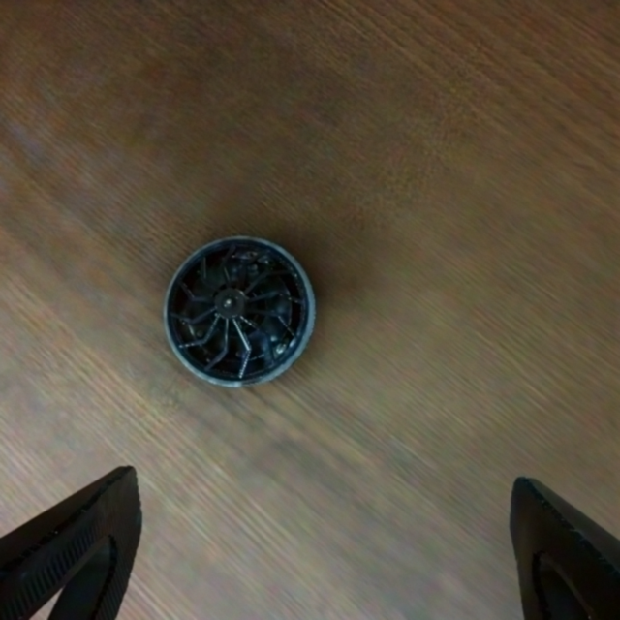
* **the small black disc near (237,320) z distance from camera:** 14 cm
* **pixel (133,96) depth:** 18 cm
* **3D dist the small black disc near (237,320) to pixel (149,430):** 6 cm
